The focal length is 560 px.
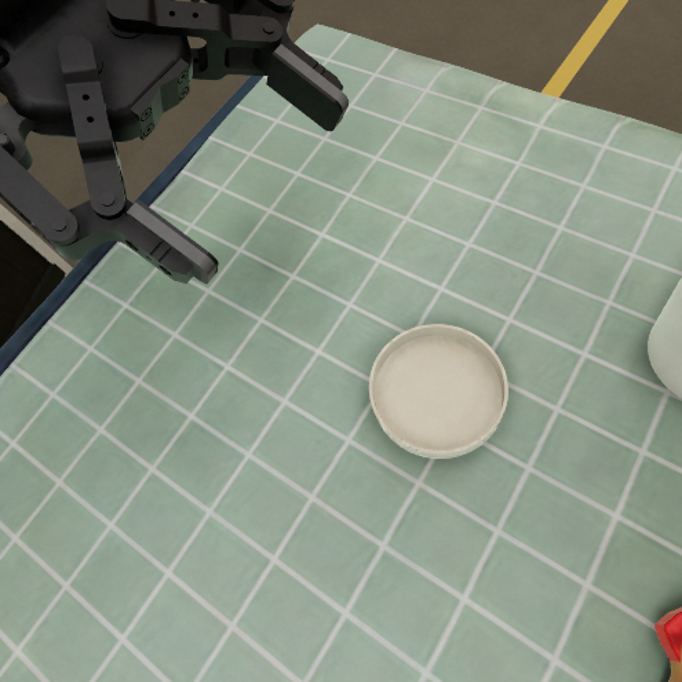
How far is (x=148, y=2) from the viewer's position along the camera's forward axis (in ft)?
0.697

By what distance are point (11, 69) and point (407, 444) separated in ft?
0.818

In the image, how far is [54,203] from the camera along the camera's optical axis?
20.0 cm

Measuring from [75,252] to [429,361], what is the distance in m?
0.209

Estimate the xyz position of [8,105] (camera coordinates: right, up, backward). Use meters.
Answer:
(-0.126, 0.090, -0.208)

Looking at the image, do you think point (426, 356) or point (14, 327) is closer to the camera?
point (426, 356)

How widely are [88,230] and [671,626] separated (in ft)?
0.969

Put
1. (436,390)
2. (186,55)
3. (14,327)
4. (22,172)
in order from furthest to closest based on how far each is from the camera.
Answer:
(14,327) → (436,390) → (186,55) → (22,172)

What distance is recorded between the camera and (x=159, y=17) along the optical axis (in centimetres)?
21.5

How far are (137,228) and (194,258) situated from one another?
0.025 meters

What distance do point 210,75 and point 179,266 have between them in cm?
9.9

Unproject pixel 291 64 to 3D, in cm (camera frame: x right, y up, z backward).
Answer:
(-2.1, 11.7, -23.2)

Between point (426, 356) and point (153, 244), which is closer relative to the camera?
point (153, 244)

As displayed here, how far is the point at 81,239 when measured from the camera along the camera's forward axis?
205 mm

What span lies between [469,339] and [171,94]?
211 mm

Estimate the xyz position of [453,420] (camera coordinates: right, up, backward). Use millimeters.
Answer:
(65, -46, -327)

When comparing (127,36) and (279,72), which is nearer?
(127,36)

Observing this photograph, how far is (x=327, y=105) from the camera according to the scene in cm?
23.8

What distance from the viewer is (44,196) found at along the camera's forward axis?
199 millimetres

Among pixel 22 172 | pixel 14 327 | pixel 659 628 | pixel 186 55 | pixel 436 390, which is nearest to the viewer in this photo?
pixel 22 172

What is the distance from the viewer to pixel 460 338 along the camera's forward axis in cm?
34.5

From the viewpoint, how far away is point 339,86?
0.240 metres

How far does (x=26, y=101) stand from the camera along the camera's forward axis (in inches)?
8.04
